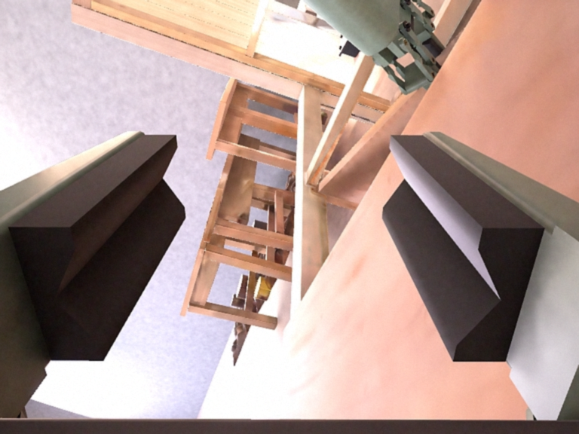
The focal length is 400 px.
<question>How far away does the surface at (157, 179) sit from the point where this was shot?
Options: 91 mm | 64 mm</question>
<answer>91 mm</answer>
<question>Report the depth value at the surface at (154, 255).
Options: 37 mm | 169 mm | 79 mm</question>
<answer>79 mm</answer>
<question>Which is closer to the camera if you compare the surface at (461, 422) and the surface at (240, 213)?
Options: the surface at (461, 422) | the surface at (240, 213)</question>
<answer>the surface at (461, 422)</answer>
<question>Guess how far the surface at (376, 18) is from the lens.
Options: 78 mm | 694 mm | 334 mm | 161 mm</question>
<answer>334 mm</answer>
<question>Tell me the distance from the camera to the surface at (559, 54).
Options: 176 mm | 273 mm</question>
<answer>176 mm</answer>
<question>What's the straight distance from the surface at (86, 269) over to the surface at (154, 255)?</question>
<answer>18 mm</answer>
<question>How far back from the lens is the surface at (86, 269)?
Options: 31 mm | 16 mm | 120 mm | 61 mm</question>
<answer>61 mm</answer>
